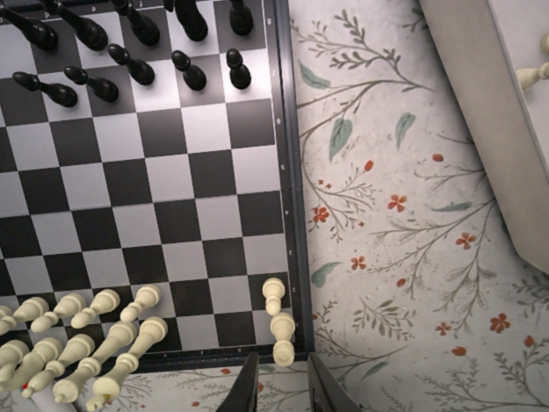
Question: What's the distance to the black chess rook at pixel (243,15) from the camera position?
Answer: 9.9 centimetres

Question: The black chess knight at pixel (184,11) or the white chess bishop at pixel (81,344), which one's closer?
Answer: the black chess knight

Question: Along the viewing direction, how far away is the white chess pawn at pixel (26,314)?
Answer: 12.7 centimetres

